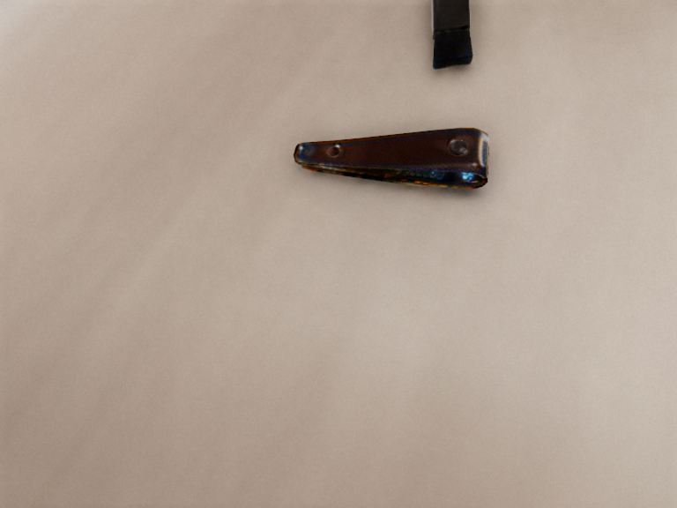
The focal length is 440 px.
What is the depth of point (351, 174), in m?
0.119
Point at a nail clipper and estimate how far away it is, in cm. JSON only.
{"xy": [453, 148], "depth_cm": 10.8}
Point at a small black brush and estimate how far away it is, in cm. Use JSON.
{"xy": [453, 27], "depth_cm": 13.8}
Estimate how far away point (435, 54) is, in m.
0.134
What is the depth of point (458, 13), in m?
0.141
